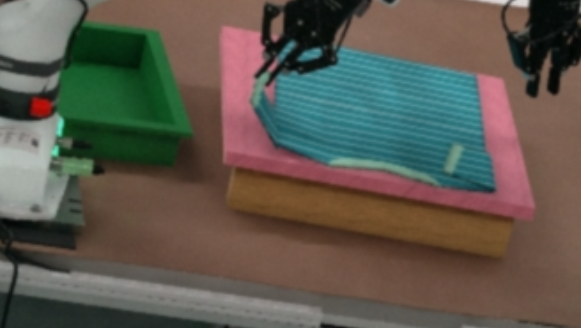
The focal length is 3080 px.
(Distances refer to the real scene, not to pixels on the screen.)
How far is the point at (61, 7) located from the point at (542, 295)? The distance is about 0.78 meters.
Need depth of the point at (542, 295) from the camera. The camera is 4.26 meters from the point at (542, 295).
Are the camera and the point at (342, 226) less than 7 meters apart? Yes.
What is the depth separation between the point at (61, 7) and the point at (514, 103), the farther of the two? Estimated 0.83 meters.
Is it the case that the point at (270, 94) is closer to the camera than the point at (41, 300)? Yes.
